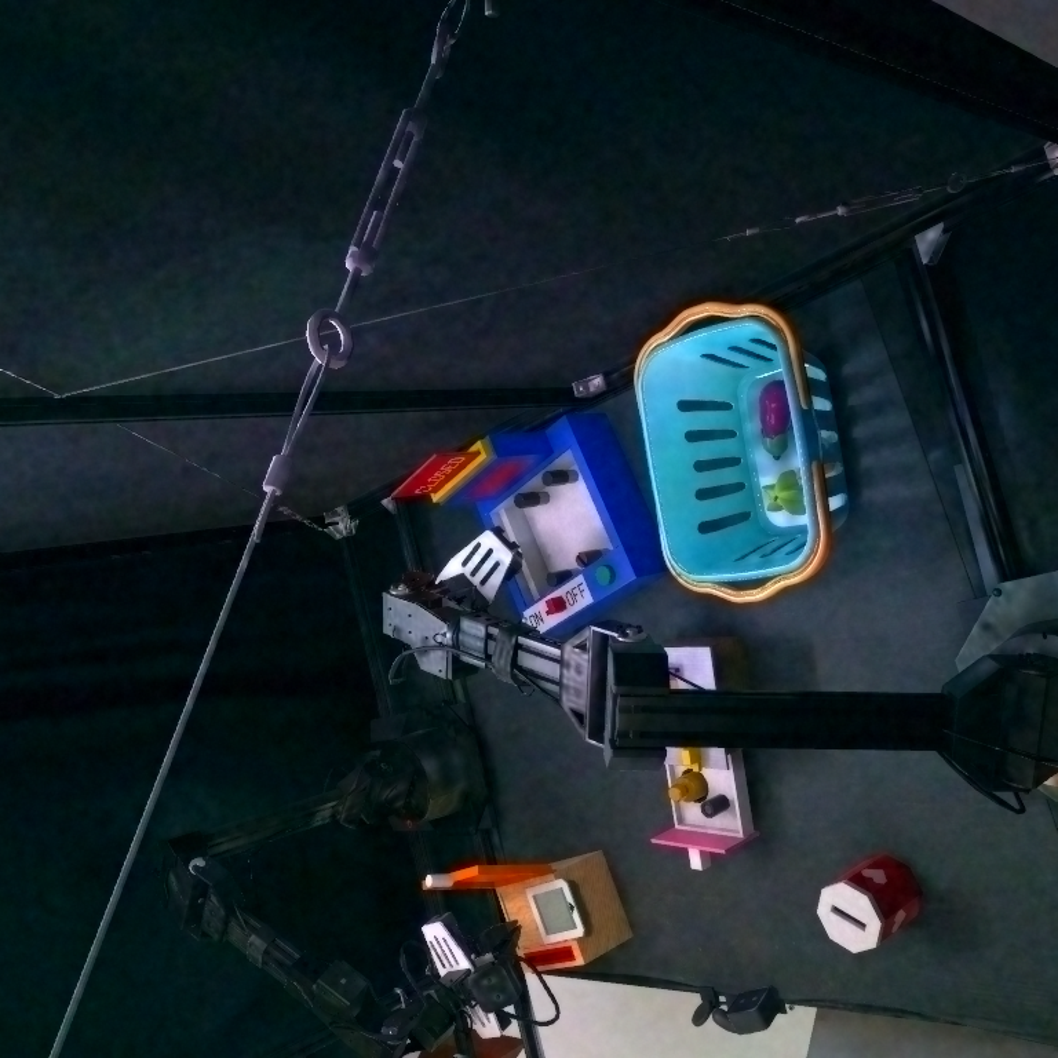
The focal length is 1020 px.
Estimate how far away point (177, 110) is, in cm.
49.3
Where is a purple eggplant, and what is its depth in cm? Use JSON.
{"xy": [779, 422], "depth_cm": 104.9}
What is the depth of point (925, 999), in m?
1.03
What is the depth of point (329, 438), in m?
1.20
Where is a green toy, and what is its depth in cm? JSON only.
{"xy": [787, 485], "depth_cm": 105.7}
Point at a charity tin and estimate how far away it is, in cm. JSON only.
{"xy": [876, 897], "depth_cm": 97.6}
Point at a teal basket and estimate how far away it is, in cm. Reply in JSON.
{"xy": [664, 426], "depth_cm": 105.9}
